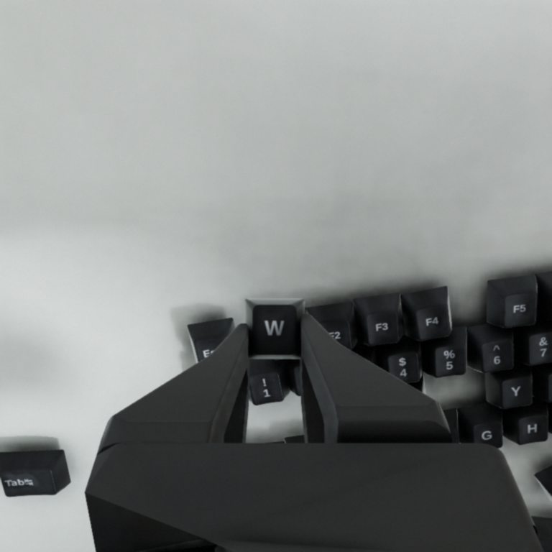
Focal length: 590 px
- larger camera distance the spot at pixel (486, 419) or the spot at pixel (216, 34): spot at pixel (486, 419)
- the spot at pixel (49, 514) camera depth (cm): 27.1
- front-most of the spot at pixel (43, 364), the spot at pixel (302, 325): spot at pixel (302, 325)
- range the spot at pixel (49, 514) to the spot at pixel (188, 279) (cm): 13.8
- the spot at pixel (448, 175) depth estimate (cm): 21.3
